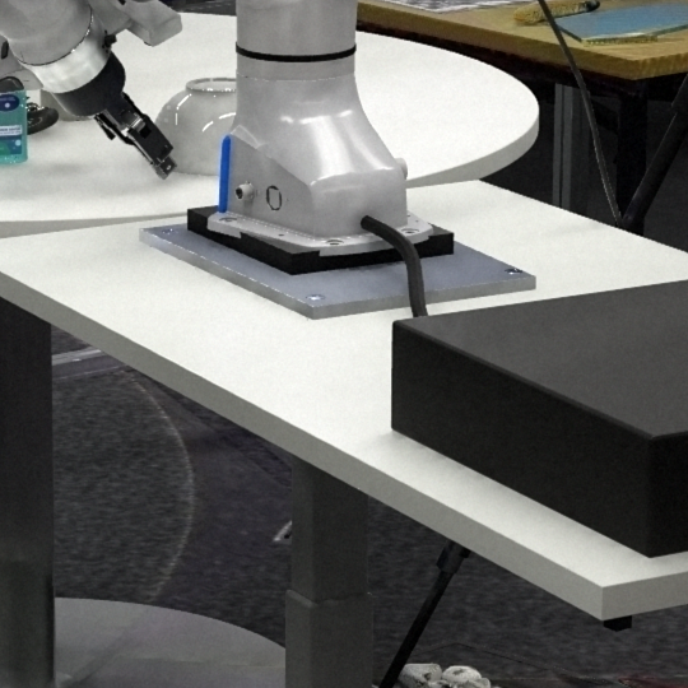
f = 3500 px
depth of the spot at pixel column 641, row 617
4.48 meters
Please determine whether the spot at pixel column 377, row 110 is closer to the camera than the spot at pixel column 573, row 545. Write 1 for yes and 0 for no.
0
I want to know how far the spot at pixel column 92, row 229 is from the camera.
3.35 meters
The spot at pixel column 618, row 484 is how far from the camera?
2.44 meters
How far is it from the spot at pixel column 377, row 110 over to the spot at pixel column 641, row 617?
0.90 meters
